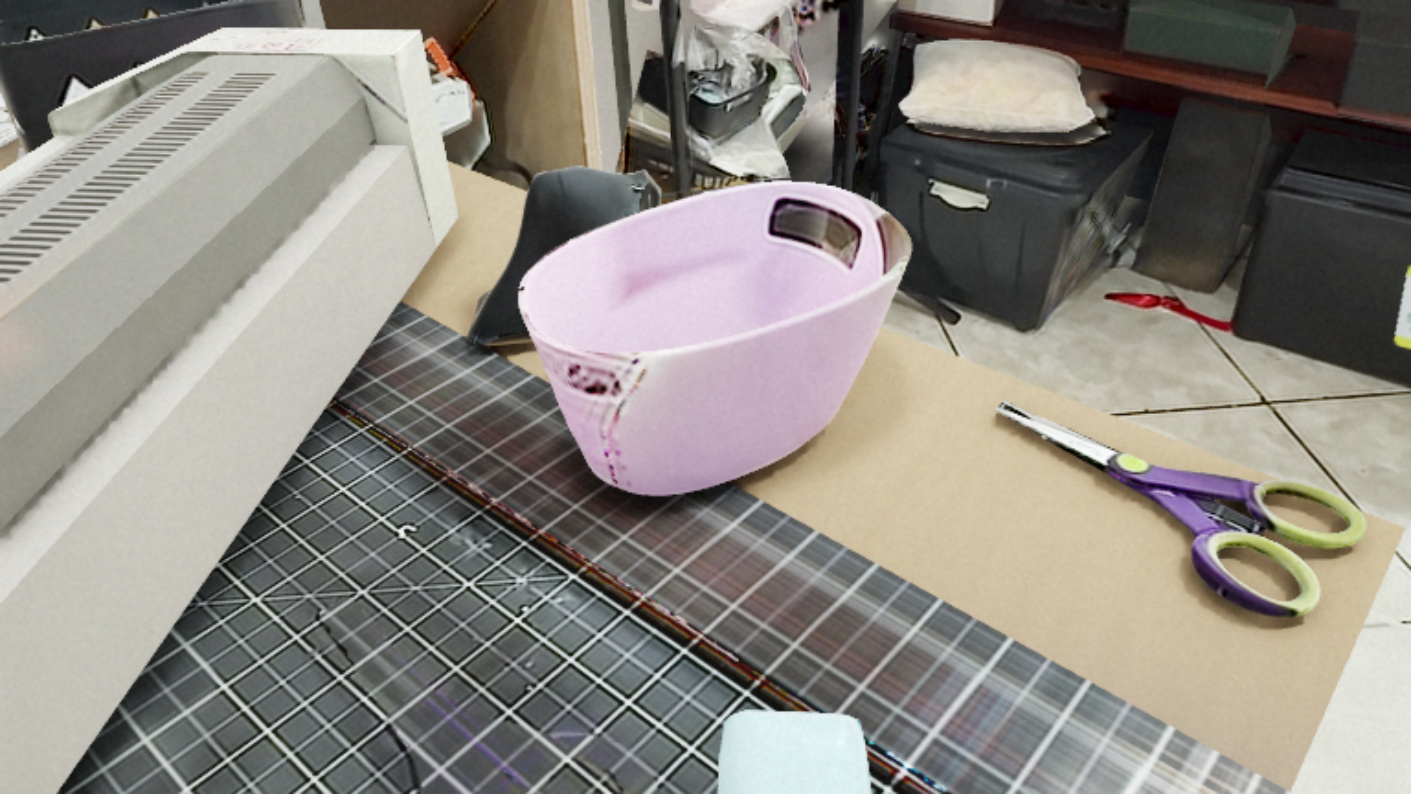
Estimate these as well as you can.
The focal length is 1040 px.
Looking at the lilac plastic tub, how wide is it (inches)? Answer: 5.3in
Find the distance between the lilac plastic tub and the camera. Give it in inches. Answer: 17.3in
